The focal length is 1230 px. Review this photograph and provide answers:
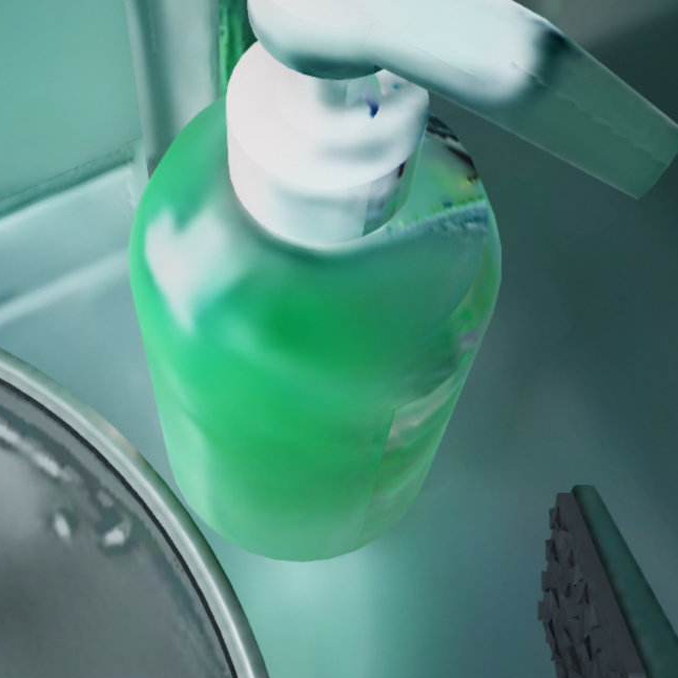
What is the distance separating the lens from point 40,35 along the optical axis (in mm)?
280

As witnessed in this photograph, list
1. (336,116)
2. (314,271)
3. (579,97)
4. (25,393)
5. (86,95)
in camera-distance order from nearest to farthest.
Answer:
(579,97) < (336,116) < (314,271) < (25,393) < (86,95)

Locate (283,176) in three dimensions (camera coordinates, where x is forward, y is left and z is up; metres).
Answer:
(0.182, 0.008, 0.024)

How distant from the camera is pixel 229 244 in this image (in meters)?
0.206

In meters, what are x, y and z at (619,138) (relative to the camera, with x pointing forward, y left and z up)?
(0.150, -0.034, 0.024)

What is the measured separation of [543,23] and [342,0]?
0.025 metres

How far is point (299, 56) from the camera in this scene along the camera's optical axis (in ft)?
0.524

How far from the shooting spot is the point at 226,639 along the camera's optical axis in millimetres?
244

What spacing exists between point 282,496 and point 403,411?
0.048 meters

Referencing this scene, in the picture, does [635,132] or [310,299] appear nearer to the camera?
[635,132]

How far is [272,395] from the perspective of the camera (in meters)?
0.213

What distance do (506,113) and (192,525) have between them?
0.131 metres

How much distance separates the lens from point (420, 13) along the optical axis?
0.151 meters

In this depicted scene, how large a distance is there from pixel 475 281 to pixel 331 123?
0.156 feet

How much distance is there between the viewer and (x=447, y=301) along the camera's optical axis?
212mm

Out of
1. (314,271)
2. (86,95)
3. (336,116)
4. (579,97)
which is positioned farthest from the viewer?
(86,95)

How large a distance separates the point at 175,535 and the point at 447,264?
0.085 metres

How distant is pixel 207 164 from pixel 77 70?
0.101 meters

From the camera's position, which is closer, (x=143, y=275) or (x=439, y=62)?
(x=439, y=62)

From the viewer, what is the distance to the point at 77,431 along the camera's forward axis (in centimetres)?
26.4

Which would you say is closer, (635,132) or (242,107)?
(635,132)

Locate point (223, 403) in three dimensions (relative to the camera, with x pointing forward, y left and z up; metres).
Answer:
(0.219, 0.021, -0.011)

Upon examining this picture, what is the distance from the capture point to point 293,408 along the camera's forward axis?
21.4 cm
